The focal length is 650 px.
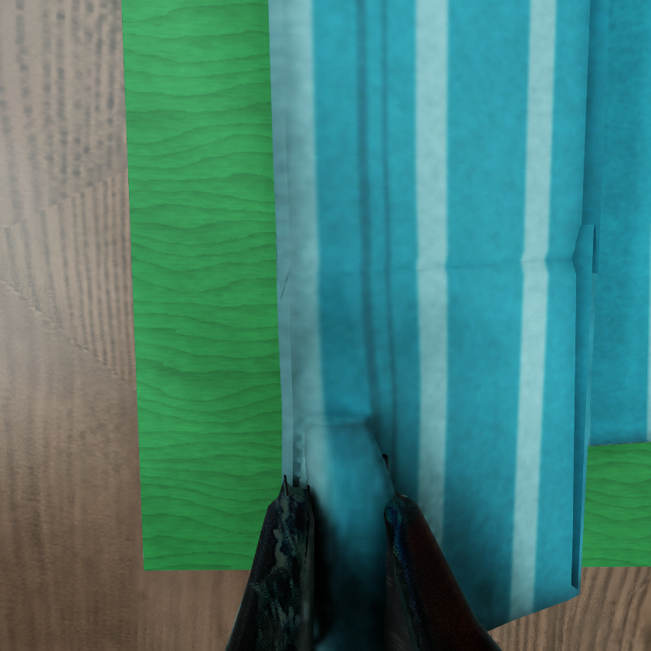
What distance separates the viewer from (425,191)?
109 mm

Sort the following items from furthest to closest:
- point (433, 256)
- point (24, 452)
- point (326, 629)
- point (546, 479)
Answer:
point (24, 452) → point (546, 479) → point (433, 256) → point (326, 629)

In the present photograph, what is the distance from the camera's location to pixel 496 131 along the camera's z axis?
0.382 ft

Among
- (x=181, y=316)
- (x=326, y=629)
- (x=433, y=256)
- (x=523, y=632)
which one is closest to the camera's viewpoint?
(x=326, y=629)

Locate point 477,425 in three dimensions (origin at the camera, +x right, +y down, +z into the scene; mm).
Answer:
(28, 18, 120)

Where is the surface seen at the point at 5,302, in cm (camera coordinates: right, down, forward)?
(-13.6, -1.0, 27.4)

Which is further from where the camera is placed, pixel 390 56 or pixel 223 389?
pixel 223 389

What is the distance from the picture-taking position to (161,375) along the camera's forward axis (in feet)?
0.679

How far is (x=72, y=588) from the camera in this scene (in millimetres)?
295

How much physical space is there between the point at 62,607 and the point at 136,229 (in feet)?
0.643

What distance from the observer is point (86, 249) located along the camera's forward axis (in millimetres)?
272

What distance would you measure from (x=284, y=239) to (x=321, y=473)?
0.035 meters

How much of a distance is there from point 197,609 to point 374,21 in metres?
0.275

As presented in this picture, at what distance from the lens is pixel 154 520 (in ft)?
0.703

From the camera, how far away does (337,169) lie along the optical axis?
100mm

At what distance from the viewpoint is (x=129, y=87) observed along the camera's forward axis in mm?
193

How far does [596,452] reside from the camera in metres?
0.217

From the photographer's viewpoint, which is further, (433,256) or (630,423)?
(630,423)

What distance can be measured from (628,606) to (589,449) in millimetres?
139

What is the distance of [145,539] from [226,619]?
0.354ft

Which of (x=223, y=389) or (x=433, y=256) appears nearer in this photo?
(x=433, y=256)

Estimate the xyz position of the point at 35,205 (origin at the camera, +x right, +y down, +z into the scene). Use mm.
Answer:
(-121, -50, 268)

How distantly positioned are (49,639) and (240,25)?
0.277m
